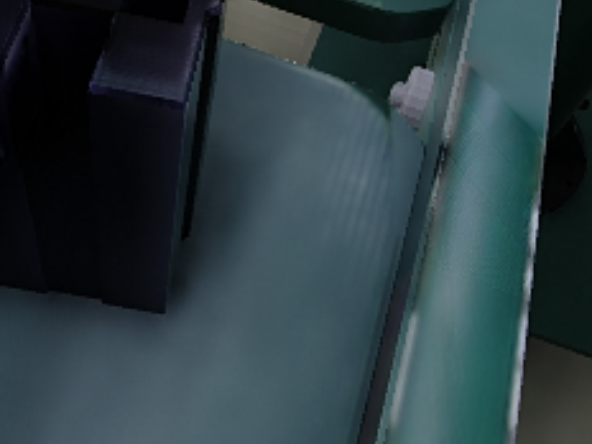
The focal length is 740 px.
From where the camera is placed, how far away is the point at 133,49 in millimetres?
171

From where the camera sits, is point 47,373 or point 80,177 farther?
point 47,373

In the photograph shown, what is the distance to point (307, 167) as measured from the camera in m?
0.317

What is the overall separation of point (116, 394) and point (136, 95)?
0.129 metres

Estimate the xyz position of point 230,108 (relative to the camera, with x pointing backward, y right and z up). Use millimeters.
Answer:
(-325, -29, 51)

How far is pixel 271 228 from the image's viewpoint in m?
0.300

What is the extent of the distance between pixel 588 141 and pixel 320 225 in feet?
2.548

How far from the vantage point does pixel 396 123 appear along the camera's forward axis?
0.338m

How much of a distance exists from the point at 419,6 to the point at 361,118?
85 mm

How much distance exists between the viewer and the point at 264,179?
0.310 m

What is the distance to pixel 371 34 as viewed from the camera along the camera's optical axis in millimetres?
387

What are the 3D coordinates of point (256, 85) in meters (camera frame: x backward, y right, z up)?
(-0.334, -0.018, 0.062)

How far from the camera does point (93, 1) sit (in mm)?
176

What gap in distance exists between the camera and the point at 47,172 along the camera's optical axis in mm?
200

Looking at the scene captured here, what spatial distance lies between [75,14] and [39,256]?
0.318 feet

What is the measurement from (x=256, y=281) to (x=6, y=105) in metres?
0.136

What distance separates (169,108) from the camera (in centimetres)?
16.8

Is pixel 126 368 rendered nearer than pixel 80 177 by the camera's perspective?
No

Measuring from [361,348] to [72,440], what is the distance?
105mm

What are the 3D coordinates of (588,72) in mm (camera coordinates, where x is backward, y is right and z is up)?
(-752, 298, 153)
